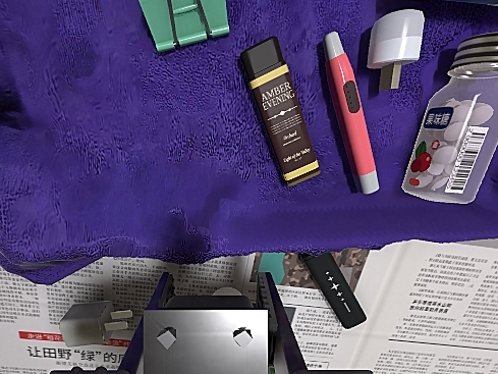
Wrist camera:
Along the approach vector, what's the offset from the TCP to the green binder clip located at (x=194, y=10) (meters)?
0.040 m
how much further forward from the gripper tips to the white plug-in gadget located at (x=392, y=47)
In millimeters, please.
34 mm
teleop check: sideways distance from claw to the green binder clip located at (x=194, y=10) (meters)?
left: 0.011 m
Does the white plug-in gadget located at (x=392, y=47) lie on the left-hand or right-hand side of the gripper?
right
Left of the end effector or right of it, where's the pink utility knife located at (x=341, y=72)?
right
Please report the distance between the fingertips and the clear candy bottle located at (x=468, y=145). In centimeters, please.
16.0 cm
